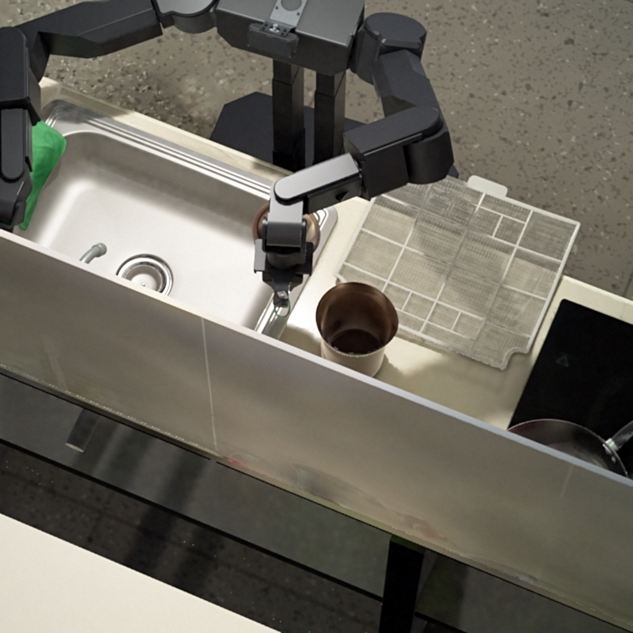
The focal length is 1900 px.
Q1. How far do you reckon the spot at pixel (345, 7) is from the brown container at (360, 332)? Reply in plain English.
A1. The estimated distance from the brown container at (360, 332) to the spot at pixel (345, 7) is 2.0 ft.

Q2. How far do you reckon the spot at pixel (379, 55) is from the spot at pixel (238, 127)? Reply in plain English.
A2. The estimated distance from the spot at pixel (238, 127) to the spot at pixel (379, 55) is 3.9 ft.

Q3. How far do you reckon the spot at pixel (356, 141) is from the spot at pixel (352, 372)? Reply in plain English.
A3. The estimated distance from the spot at pixel (352, 372) to the spot at pixel (356, 141) is 1.6 ft.

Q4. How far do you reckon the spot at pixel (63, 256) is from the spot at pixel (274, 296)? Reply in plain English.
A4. The estimated distance from the spot at pixel (274, 296) to the spot at pixel (63, 256) is 1.3 ft.

